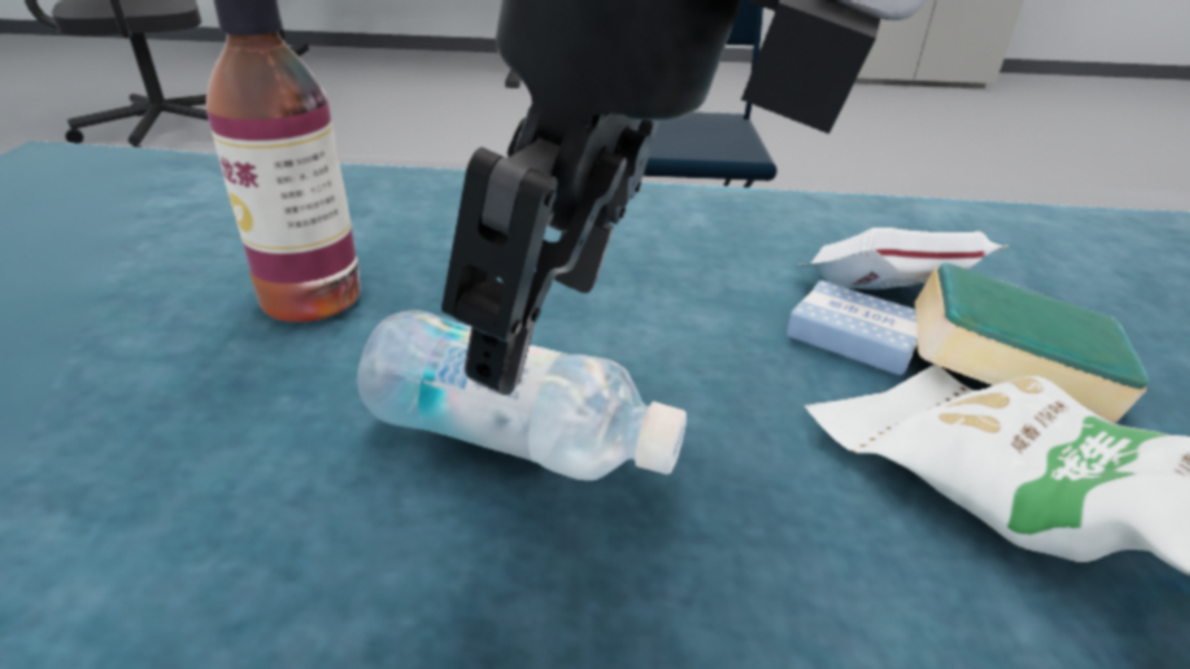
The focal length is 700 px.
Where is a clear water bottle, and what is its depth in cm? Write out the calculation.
Pixel: (412, 364)
Opposite edges: (361, 356), (639, 432)
Size in the image = √((639 - 361)² + (432 - 356)²) = 288 px
Physical size ≈ 13.8 cm
Distance from the camera = focal length × physical size / size in the image = 700 × 13.8 / 288 = 33.5 cm
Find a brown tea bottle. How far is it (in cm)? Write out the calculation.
Pixel: (251, 106)
Opposite edges: (249, 35), (320, 318)
Size in the image = √((320 - 249)² + (318 - 35)²) = 292 px
Physical size ≈ 16.5 cm
Distance from the camera = focal length × physical size / size in the image = 700 × 16.5 / 292 = 39.6 cm
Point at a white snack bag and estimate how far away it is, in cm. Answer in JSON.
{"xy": [1015, 459], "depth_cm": 30.4}
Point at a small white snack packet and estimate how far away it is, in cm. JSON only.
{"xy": [904, 256], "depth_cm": 43.5}
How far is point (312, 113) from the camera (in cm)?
38.5
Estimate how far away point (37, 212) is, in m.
0.56
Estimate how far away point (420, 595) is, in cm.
28.6
